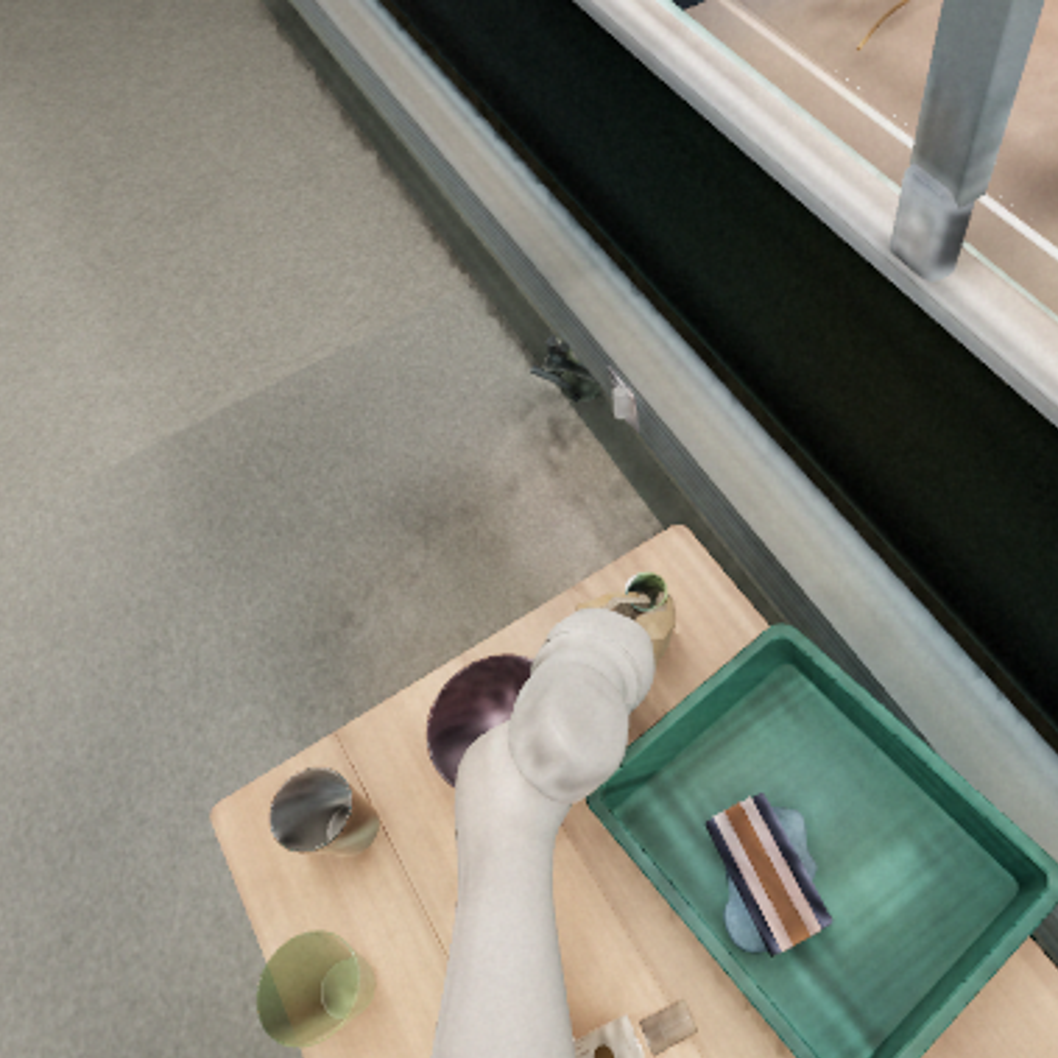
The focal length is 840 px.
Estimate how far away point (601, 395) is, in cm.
163.6
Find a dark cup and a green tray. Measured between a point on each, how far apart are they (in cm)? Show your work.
Dark cup: at (308, 799), depth ≈ 80.1 cm
Green tray: at (880, 981), depth ≈ 74.1 cm
Gap in the image plane ≈ 55.0 cm
Depth gap = 80.1 - 74.1 = 6.0 cm
Total distance = √(gap in the image plane² + depth gap²) = √(55.0² + 6.0²) = 55.3 cm
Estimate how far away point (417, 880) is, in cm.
81.3
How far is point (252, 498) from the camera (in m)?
1.589
